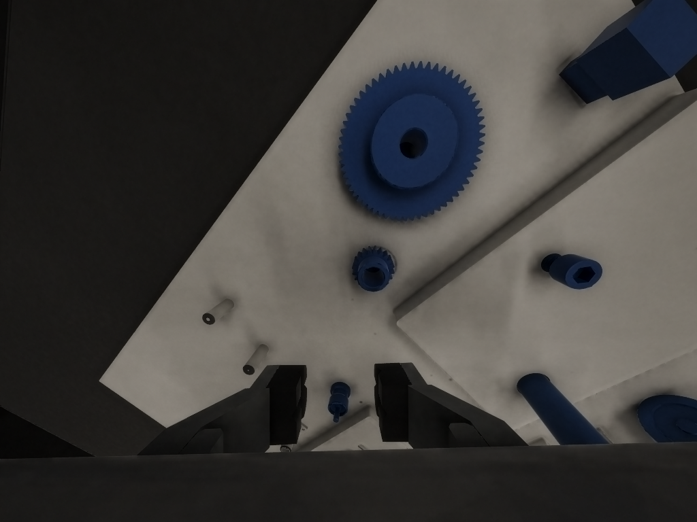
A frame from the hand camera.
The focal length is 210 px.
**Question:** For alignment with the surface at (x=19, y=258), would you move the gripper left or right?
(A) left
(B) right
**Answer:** A

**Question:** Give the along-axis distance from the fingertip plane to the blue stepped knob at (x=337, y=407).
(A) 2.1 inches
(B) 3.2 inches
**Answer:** A

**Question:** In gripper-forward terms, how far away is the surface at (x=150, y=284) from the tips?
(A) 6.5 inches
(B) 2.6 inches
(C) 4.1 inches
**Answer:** B

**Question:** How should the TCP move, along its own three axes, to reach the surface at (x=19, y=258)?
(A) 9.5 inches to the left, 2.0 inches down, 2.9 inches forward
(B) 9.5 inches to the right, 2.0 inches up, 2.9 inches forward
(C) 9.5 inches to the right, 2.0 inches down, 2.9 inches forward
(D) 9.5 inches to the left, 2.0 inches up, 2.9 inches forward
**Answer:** D

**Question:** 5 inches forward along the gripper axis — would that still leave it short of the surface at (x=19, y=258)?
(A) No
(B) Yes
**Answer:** A

